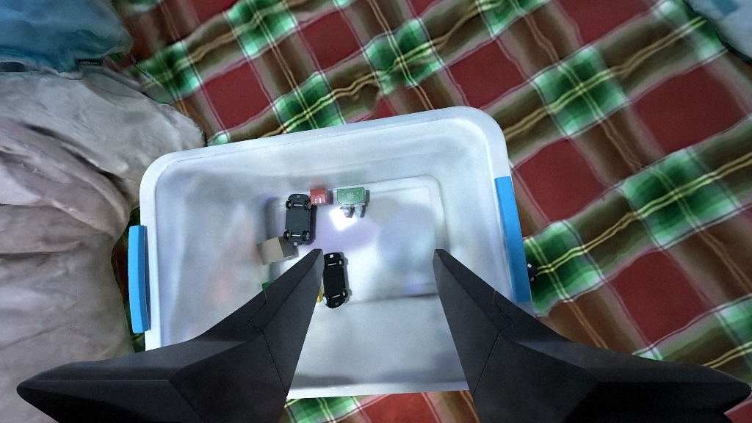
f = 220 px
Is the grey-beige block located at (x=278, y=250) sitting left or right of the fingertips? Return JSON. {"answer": "left"}
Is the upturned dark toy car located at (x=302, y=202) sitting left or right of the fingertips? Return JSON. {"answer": "left"}
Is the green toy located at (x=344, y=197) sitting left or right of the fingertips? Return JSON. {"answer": "left"}
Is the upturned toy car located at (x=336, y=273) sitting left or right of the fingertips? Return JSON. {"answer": "left"}
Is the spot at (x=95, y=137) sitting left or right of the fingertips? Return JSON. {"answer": "left"}
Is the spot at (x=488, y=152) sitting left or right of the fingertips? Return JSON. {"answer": "right"}
